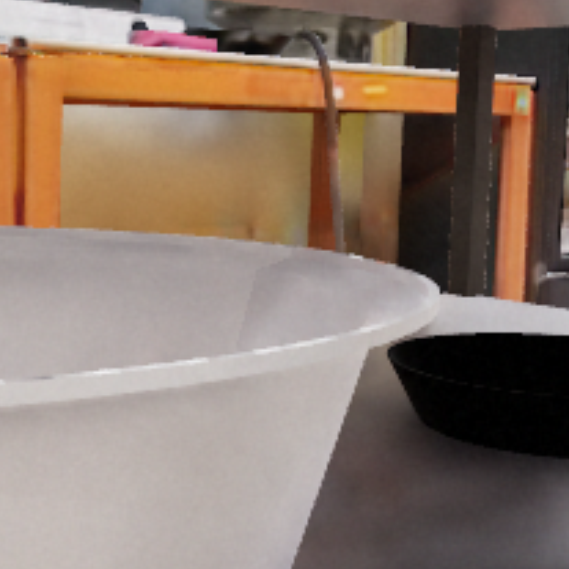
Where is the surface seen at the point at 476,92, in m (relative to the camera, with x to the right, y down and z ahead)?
(0.244, -0.244, 1.530)

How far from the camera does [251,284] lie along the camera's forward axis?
0.614m

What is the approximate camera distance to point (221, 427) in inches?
13.80

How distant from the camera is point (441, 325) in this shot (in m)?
1.318

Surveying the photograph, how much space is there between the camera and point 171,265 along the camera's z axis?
2.136 ft

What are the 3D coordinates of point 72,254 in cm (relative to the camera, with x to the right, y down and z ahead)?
(-11.8, -1.7, 67.3)

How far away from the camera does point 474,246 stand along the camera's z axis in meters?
1.558

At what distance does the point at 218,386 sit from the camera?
1.121ft

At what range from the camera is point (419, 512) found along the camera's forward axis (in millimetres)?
661

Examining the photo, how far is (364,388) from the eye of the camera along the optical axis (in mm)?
976

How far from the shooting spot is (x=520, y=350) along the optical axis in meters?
0.989

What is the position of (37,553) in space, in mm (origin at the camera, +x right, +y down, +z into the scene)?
(-65, 71, 320)
